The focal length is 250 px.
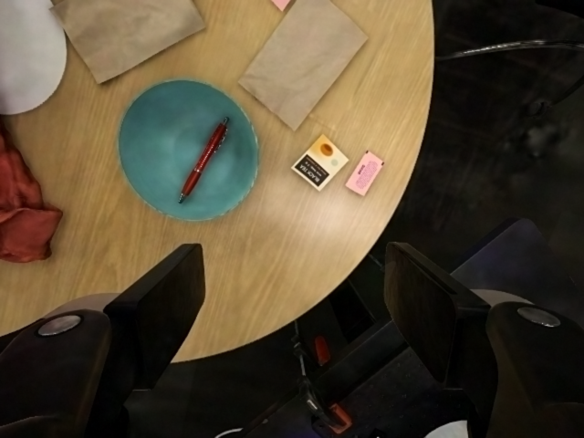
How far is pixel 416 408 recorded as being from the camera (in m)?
0.40

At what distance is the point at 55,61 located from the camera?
0.34 m

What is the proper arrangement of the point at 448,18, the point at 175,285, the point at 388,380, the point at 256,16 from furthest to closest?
the point at 448,18, the point at 388,380, the point at 256,16, the point at 175,285

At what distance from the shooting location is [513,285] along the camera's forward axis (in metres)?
0.38

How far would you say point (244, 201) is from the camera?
39.7 cm

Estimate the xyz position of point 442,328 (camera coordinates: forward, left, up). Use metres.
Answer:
(0.053, -0.031, -0.023)

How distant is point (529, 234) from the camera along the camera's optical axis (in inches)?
14.60

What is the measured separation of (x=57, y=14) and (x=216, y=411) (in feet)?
5.21

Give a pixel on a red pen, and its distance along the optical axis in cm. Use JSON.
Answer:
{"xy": [195, 177], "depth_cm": 35.5}

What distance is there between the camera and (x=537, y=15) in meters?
1.04

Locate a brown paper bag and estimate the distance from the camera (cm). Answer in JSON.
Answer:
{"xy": [292, 94], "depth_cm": 37.0}

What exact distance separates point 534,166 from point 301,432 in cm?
144.2

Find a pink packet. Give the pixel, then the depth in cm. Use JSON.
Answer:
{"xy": [363, 180], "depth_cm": 39.6}

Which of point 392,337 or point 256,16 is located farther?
point 392,337

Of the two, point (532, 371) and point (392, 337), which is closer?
point (532, 371)

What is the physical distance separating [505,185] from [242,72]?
4.344 feet

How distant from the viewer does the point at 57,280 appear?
1.323ft

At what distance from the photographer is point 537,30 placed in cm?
105.2

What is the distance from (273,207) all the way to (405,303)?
34.0 centimetres

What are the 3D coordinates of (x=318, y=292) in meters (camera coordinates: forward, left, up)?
(0.432, -0.044, -0.125)
